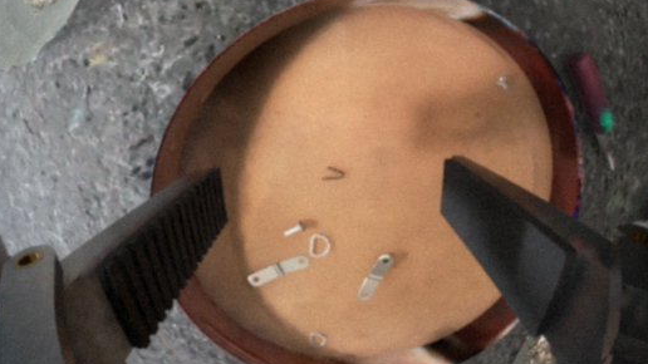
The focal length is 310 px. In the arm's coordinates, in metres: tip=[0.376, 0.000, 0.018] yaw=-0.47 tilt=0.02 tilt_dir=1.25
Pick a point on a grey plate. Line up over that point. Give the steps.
Grey plate: pixel (6, 24)
Where the gripper would land: (332, 157)
Gap right in the image ≈ -0.233 m
Gap up in the image ≈ 0.116 m
Image right, in the arm's axes = (cos(yaw), sin(yaw)) = (cos(-0.47), sin(-0.47)) = (0.892, -0.453)
Image up, in the arm's axes = (-sin(yaw), cos(yaw)) = (0.453, 0.892)
Move = gap right × image right + gap up × image up = -0.233 × (0.892, -0.453) + 0.116 × (0.453, 0.892) = (-0.155, 0.209) m
Target = tip + move = (0.376, 0.000) + (-0.155, 0.209) = (0.221, 0.209) m
Length of the move = √((-0.155)² + 0.209²) = 0.260 m
Lined up already (within 0.02 m)? 0.260 ≥ 0.02, so no
